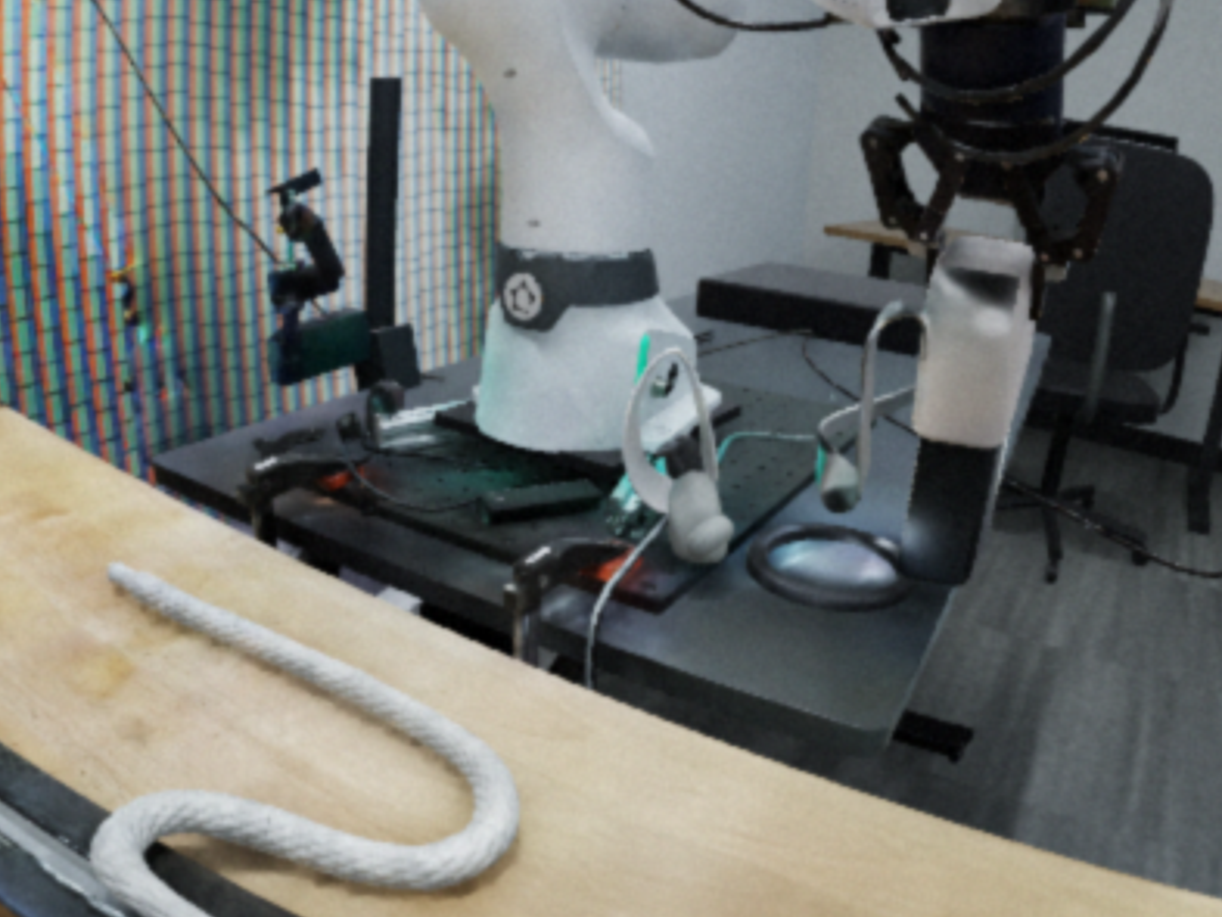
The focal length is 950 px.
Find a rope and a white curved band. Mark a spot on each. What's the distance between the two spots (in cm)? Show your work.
Rope: pixel (489, 825), depth: about 35.1 cm
White curved band: pixel (688, 458), depth: about 58.3 cm
Gap in the image plane: about 16.6 cm
Depth gap = 58.3 - 35.1 = 23.2 cm
Straight-line distance = sqrt(gap in the image plane^2 + depth gap^2) = sqrt(16.6^2 + 23.2^2) = 28.5 cm
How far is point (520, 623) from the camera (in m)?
0.503
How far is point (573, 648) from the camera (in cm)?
51.6
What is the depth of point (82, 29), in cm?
109.3
